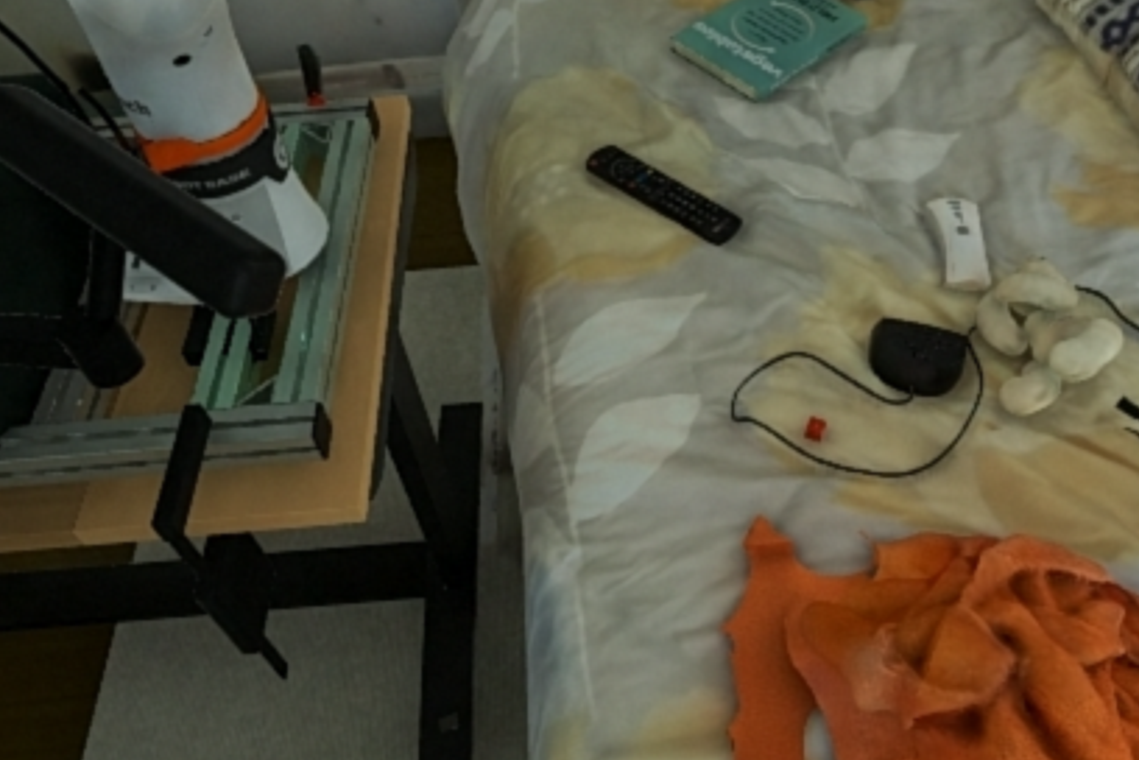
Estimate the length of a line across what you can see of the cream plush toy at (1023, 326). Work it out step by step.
True span ≈ 12.5 cm
Edge pixels: (990, 290), (1074, 382)
Span in the image = √((1074 - 990)² + (382 - 290)²) = 125 px
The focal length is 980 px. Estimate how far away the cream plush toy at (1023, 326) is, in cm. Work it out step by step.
Depth = focal length × true span / span in the image = 980 × 12.5 / 125 = 98.0 cm
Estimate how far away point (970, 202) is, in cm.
114.4
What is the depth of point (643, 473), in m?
0.921
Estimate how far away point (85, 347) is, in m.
0.431
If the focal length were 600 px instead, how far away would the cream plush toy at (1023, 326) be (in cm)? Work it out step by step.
Depth = focal length × true span / span in the image = 600 × 12.5 / 125 = 60.0 cm
